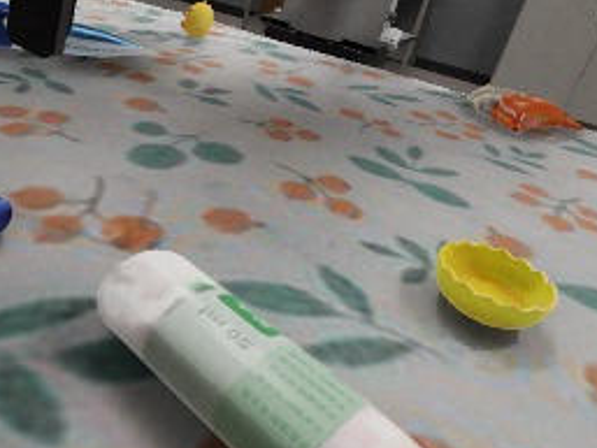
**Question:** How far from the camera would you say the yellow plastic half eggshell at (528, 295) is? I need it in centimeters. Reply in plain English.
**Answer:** The yellow plastic half eggshell at (528, 295) lies at roughly 26 cm from the camera.

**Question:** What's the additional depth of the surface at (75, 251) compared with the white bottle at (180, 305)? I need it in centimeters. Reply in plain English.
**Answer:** Relative to the white bottle at (180, 305), the surface at (75, 251) is further back by 5 cm.

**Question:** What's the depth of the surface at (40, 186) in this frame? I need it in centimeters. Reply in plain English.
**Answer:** By my estimate, the surface at (40, 186) is 25 cm from the camera.

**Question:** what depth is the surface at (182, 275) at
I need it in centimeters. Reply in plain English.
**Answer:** Seen from the camera, the surface at (182, 275) lies at a depth of 17 cm.

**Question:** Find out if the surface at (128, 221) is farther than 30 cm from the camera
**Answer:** Nope.

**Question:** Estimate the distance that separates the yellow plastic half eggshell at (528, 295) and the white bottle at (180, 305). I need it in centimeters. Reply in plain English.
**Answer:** Going straight from the yellow plastic half eggshell at (528, 295) to the white bottle at (180, 305) covers 17 cm.

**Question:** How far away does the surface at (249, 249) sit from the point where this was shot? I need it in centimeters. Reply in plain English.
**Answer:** Seen from the camera, the surface at (249, 249) lies at a depth of 25 cm.

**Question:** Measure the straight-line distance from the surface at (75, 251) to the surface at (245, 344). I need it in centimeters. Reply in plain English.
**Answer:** The real-world distance between the surface at (75, 251) and the surface at (245, 344) is approximately 10 cm.

